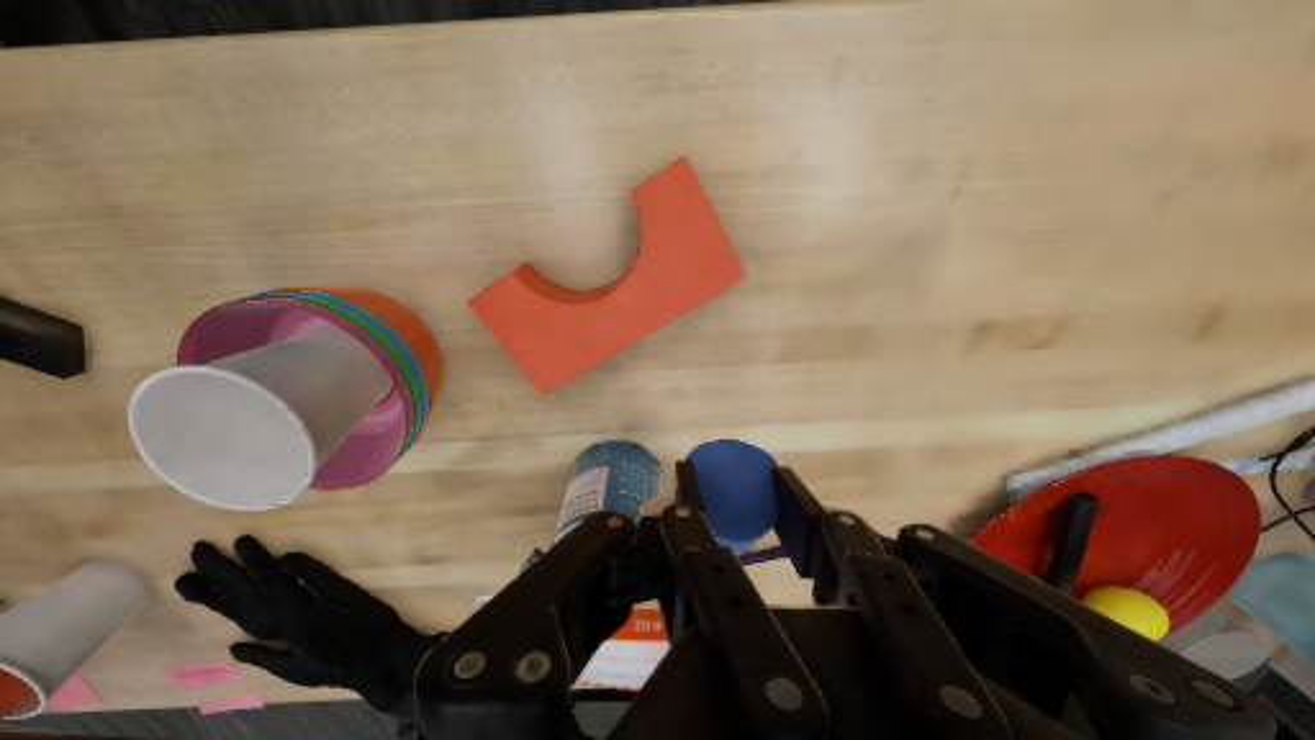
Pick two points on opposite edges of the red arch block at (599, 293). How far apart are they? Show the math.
Actual size: about 14.9 cm
Edge pixels: (508, 354), (716, 215)
Apparent size = sqrt((716 - 508)^2 + (354 - 215)^2) = 250 px
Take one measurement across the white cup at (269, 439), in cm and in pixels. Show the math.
Actual size: about 7.6 cm
Edge pixels: (247, 352), (286, 503)
Apparent size = sqrt((286 - 247)^2 + (503 - 352)^2) = 156 px
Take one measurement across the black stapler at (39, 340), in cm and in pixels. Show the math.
Actual size: about 4.2 cm
Edge pixels: (30, 368), (49, 313)
Apparent size = sqrt((49 - 30)^2 + (368 - 313)^2) = 58 px
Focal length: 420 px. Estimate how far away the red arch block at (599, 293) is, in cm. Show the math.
Depth = focal length * actual size / apparent size = 420 * 14.9 / 250 = 25.0 cm
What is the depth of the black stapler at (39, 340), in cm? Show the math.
Depth = focal length * actual size / apparent size = 420 * 4.2 / 58 = 30.4 cm
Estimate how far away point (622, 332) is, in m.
0.260
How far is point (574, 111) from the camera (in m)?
0.243
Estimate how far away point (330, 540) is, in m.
0.375
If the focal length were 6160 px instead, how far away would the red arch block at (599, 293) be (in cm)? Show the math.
Depth = focal length * actual size / apparent size = 6160 * 14.9 / 250 = 367.1 cm
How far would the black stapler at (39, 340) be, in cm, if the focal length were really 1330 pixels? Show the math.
Depth = focal length * actual size / apparent size = 1330 * 4.2 / 58 = 96.3 cm
